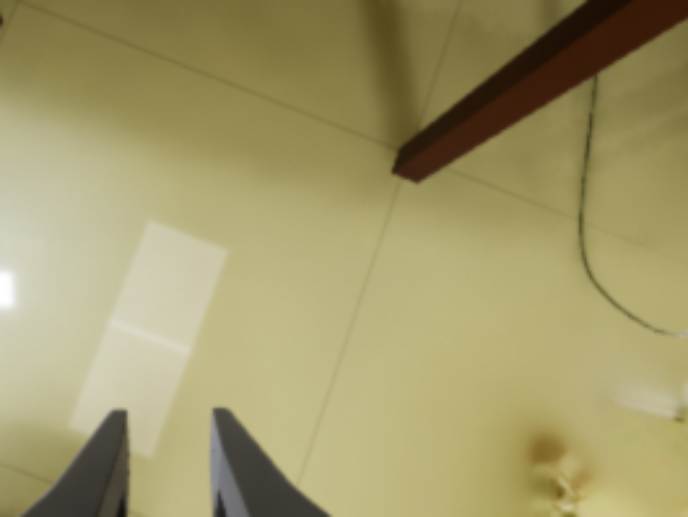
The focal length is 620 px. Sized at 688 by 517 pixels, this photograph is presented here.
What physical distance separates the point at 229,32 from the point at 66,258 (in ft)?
1.318

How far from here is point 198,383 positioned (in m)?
0.798

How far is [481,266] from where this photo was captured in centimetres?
95.9

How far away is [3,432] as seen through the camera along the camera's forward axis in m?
0.701

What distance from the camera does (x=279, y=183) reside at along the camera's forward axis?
2.885ft

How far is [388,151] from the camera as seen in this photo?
0.941m

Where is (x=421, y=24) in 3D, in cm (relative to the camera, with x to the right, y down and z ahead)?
(9.4, -34.1, 99.1)

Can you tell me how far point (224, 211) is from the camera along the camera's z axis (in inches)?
33.33

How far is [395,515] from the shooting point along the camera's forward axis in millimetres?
860

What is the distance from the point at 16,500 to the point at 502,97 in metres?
0.730

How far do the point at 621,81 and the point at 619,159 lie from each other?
0.121 m

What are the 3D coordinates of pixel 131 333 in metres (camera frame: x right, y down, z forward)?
(-0.288, 0.102, 0.777)

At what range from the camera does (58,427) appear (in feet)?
2.383

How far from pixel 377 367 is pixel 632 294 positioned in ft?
1.284

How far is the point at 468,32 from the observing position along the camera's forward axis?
1013 millimetres

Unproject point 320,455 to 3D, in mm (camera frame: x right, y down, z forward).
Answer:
(-41, 267, 838)

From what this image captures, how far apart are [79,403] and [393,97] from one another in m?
0.622
